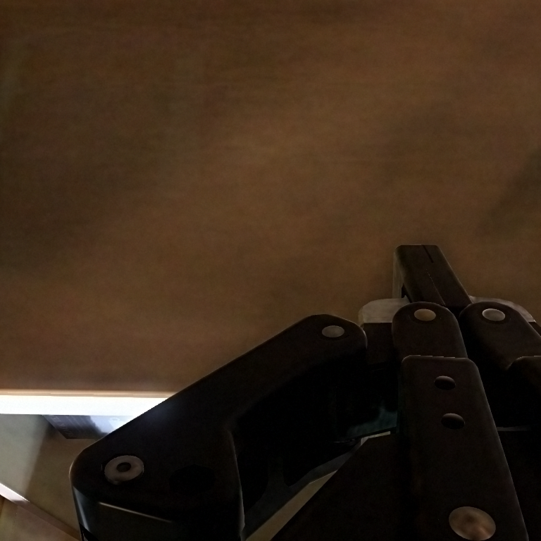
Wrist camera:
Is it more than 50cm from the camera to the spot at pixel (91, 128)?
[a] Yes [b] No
b
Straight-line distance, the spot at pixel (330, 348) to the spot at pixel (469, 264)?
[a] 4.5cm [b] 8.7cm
b
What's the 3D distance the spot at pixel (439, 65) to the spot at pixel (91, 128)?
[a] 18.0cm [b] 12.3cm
b
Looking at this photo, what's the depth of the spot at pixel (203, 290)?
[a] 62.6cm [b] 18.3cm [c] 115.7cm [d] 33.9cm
b
